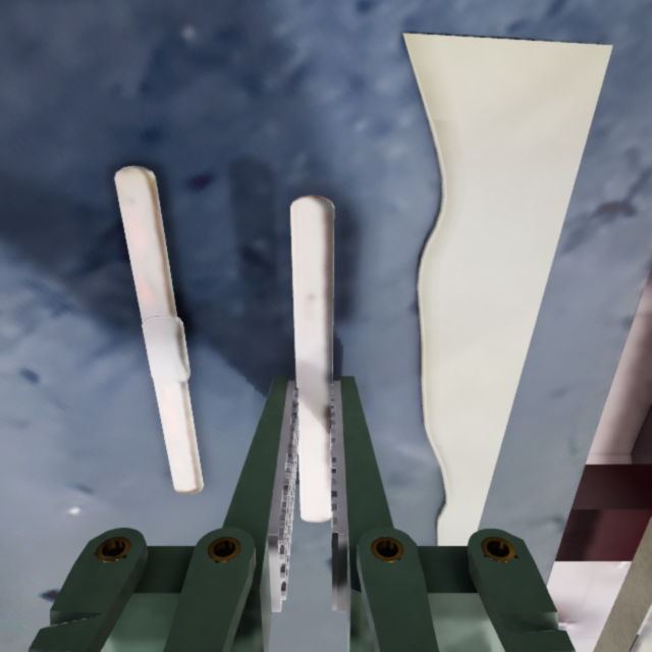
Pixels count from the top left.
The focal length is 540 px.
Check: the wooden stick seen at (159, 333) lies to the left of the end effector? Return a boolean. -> True
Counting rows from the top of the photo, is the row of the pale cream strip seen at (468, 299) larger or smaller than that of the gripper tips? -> The row number is smaller for the pale cream strip seen at (468, 299).
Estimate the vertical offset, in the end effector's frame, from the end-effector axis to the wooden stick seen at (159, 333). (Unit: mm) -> Move 23 mm up.
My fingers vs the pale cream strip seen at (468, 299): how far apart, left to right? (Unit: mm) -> Roughly 48 mm right.
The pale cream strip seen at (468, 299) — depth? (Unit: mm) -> Looks like 170 mm.
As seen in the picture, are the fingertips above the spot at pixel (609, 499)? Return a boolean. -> True.
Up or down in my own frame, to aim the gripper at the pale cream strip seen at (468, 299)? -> You'd move up.
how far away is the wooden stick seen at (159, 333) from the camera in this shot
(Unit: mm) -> The depth is 174 mm.
